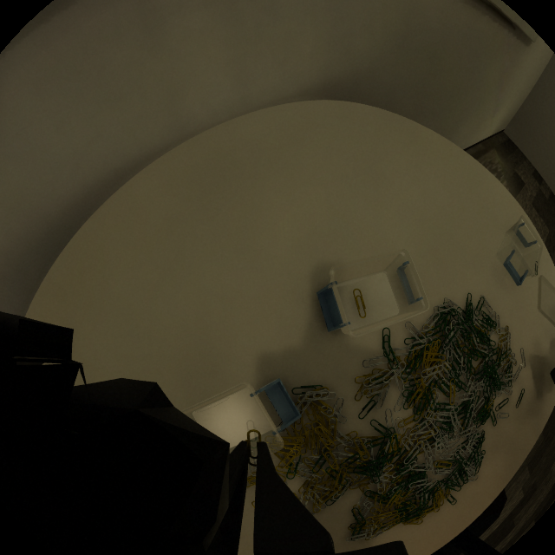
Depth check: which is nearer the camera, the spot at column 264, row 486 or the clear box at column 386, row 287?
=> spot at column 264, row 486
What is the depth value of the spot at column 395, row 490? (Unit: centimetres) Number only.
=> 16.0
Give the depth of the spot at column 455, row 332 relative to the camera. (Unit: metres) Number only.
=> 0.206
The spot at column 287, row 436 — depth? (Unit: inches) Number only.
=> 7.4
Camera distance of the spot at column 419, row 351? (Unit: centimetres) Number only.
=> 20.5
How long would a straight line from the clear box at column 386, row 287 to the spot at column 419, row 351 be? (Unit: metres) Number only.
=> 0.073
